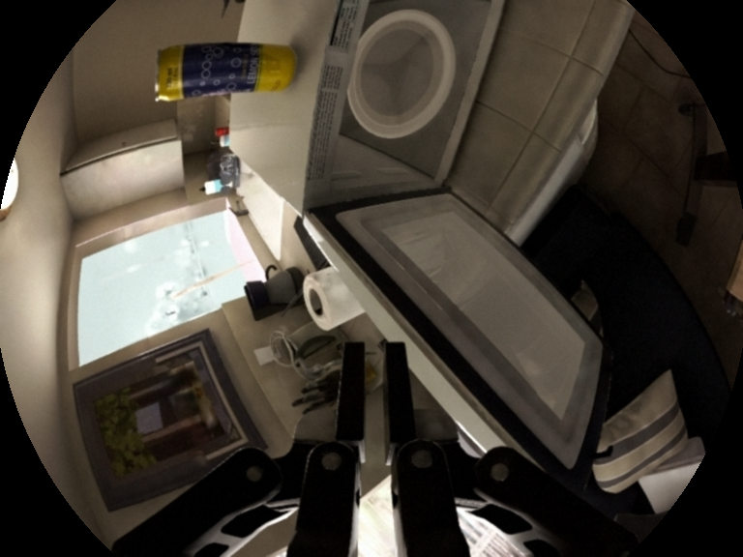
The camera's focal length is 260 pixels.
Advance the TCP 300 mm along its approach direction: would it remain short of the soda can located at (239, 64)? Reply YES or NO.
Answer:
NO
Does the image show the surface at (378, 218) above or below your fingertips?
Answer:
The surface at (378, 218) appears above the fingertips in the image.
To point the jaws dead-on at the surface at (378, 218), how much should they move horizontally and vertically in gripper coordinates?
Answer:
Move 8 mm right and 20 mm down.
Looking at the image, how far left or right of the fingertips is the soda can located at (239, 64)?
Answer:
About 125 mm left.
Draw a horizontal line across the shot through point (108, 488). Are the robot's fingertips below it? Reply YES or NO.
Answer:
NO.
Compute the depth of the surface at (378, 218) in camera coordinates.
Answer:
About 307 mm from the camera.
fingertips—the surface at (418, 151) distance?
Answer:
Approximately 432 mm.
